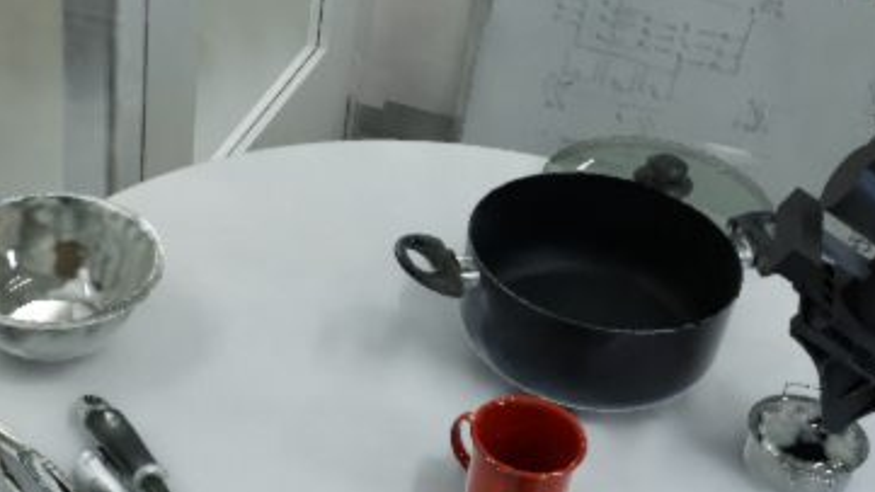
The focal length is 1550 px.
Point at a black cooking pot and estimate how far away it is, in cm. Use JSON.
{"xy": [541, 292], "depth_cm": 147.6}
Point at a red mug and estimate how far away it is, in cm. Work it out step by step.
Position in the image: (505, 485)
Edges: (465, 472), (586, 453)
Apparent size = sqrt((586 - 465)^2 + (472 - 453)^2) = 122 px
True size ≈ 9.5 cm
Distance from the camera = focal length * true size / apparent size = 1550 * 9.5 / 122 = 120.7 cm
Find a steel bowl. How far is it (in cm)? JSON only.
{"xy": [47, 241], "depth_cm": 142.0}
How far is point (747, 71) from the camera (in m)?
2.68
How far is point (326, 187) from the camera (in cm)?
159.9
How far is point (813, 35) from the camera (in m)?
2.62
